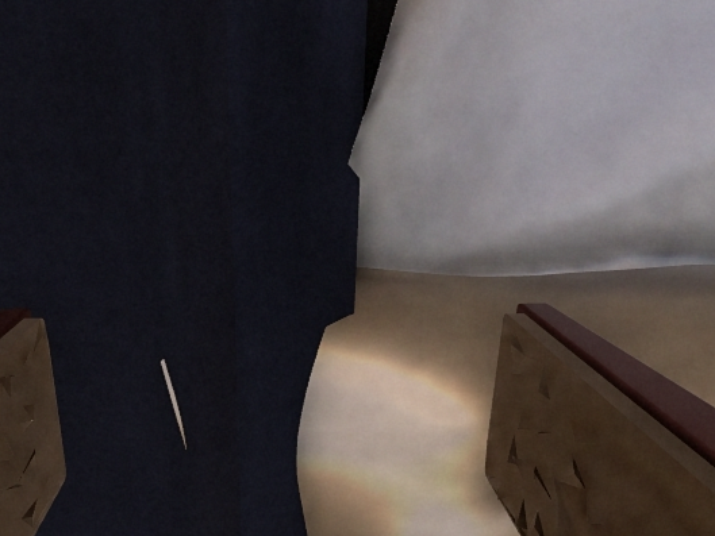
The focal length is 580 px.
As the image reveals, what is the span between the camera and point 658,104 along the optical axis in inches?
3.97

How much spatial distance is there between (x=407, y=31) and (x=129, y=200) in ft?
0.174

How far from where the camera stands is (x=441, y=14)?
8.9cm

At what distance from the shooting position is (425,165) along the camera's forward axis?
10.1 centimetres

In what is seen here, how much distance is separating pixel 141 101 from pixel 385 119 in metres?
0.040

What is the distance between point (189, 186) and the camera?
0.093m

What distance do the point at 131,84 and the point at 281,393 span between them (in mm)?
59

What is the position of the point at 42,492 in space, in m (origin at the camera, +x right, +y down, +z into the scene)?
(-0.036, 0.026, 0.060)

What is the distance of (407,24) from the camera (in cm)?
8.9

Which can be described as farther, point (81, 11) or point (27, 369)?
point (81, 11)

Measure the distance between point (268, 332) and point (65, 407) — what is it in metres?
0.047

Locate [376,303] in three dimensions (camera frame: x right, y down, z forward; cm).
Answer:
(0.3, 0.7, 10.8)

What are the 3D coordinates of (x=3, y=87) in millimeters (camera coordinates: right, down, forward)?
(-60, -31, 91)

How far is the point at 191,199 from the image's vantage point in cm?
9.3

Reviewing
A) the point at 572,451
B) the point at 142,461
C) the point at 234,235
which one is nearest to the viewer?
the point at 572,451

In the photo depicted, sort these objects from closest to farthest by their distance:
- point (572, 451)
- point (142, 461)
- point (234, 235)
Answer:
point (572, 451)
point (234, 235)
point (142, 461)

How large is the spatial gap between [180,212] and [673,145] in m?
0.083

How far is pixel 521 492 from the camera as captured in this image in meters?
0.065

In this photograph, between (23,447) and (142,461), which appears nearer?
(23,447)

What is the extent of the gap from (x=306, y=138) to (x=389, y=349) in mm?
41

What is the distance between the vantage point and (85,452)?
11.0 cm

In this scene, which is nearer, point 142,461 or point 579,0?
point 579,0

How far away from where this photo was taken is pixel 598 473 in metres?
0.050
